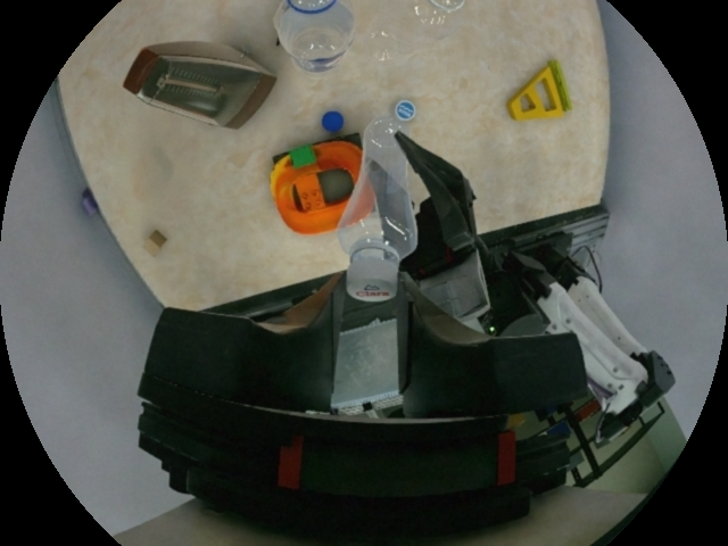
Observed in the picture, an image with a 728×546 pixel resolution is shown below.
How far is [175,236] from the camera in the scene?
35.6 centimetres

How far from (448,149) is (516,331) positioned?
28.7 cm

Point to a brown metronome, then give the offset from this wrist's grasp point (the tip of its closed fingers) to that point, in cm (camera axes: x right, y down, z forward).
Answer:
[255, 101], offset (-14.1, -21.1, 10.2)

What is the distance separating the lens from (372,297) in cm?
15.0

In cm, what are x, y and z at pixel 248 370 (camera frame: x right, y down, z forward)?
(-1.8, 1.5, 3.4)

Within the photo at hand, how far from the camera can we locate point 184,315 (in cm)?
3.6

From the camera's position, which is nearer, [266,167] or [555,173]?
[266,167]

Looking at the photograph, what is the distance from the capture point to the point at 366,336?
57.1cm

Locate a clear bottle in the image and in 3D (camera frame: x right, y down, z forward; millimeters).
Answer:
(321, 35), at (-28, -157, 112)

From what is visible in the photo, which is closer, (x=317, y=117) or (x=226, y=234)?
(x=317, y=117)

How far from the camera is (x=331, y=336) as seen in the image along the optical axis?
0.11 meters

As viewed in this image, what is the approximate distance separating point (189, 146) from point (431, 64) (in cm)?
37.3

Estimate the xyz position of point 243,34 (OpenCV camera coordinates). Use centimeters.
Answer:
(-16.1, -31.9, 20.0)

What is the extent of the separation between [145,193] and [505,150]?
2.047 ft

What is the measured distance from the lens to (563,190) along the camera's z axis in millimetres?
408

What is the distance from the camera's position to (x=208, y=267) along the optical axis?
405 mm

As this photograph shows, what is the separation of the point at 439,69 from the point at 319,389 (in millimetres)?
402

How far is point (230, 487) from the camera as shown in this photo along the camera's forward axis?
0.85 inches
